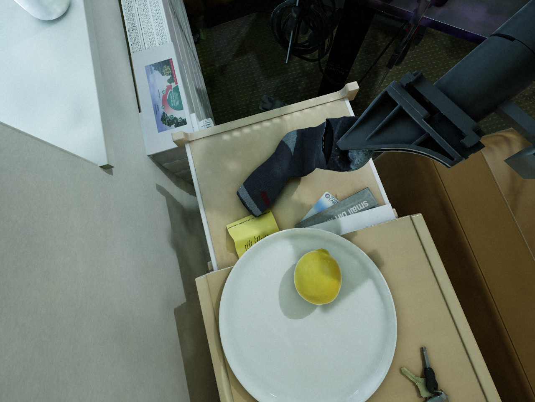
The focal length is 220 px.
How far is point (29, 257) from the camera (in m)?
0.231
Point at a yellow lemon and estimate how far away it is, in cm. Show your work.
Position in the image: (319, 271)
Edge pixels: (295, 285), (340, 269)
Size in pixels = √((340 - 295)² + (285 - 269)²) = 48 px
Physical size ≈ 6.8 cm
Distance = focal length × physical size / size in pixels = 220 × 6.8 / 48 = 31.2 cm
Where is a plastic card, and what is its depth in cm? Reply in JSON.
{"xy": [327, 202], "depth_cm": 42.2}
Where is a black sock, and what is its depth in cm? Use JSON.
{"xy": [290, 152], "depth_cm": 42.3}
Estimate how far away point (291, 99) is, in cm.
123.3
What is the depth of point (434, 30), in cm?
129.0
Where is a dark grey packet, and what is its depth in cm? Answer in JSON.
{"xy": [350, 204], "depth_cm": 41.6}
